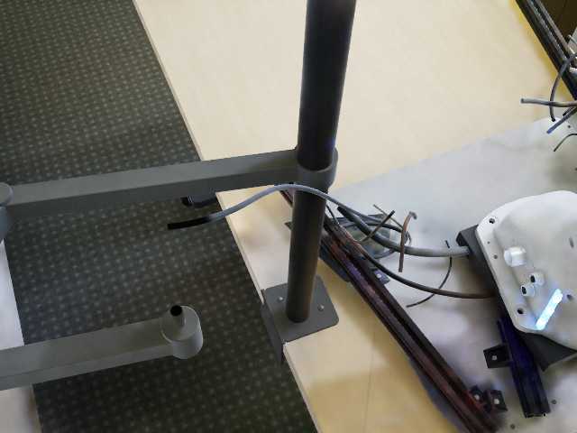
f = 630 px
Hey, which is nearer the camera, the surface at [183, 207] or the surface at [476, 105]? The surface at [476, 105].
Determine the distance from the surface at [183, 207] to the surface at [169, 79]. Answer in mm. 788 millimeters.
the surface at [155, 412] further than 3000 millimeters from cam No.
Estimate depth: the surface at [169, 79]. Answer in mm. 1052 millimeters.
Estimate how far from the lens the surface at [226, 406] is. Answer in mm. 1495 millimeters.
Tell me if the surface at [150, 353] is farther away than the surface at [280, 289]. No.
